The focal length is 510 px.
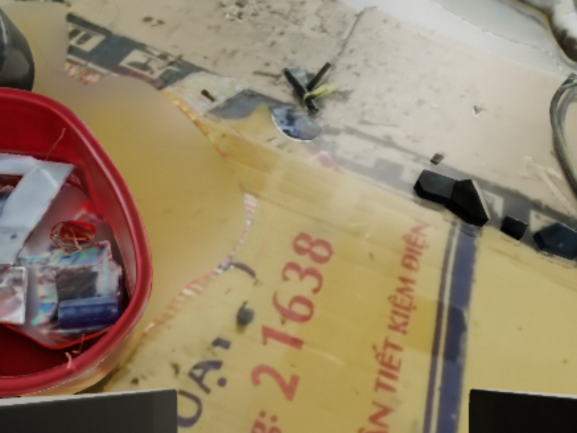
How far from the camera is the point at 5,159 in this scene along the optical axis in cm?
33.9

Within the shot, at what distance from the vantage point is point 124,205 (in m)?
0.309

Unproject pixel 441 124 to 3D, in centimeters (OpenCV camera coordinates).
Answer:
(17.0, -10.2, 54.7)

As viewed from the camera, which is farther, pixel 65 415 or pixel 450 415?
pixel 450 415

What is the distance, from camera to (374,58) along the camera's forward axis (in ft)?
1.956

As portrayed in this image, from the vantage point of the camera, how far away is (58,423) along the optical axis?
66 millimetres

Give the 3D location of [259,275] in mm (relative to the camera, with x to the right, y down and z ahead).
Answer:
(-22, 45, 397)

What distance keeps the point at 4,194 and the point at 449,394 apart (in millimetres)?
329

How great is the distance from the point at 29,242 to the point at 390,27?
50.4 centimetres

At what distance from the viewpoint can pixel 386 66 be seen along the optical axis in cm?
59.1

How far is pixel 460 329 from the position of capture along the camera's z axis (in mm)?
400

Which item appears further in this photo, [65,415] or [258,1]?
[258,1]

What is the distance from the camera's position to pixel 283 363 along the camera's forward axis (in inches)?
14.30

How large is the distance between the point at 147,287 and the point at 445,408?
0.747 feet

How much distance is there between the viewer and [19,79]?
0.394 meters

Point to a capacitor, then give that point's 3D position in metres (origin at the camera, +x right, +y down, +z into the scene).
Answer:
(69, 314), at (-0.131, 0.059, 0.317)

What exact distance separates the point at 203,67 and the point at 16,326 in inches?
12.21
